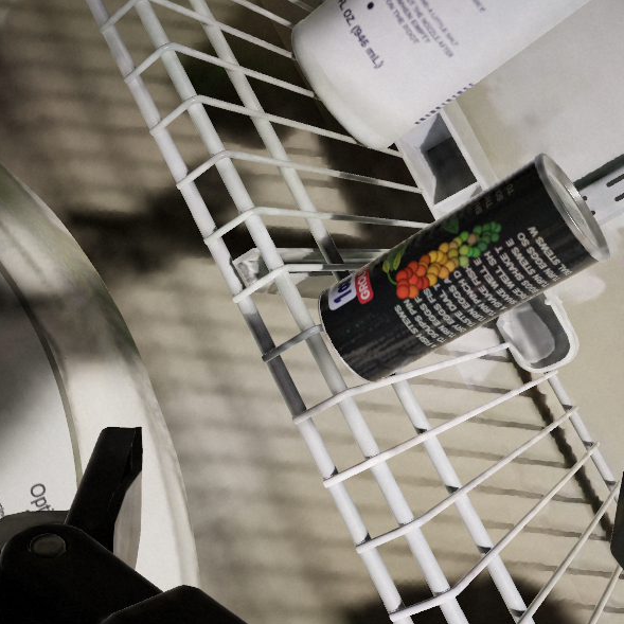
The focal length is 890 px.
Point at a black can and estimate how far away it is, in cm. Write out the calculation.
Pixel: (422, 300)
Edges: (338, 356), (583, 200)
Span in the image = √((583 − 338)² + (356 − 200)²) = 290 px
True span ≈ 9.8 cm
Depth = focal length × true span ÷ span in the image = 890 × 9.8 ÷ 290 = 30.1 cm
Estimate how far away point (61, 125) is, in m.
0.800
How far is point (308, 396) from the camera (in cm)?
68.7
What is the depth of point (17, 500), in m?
0.439
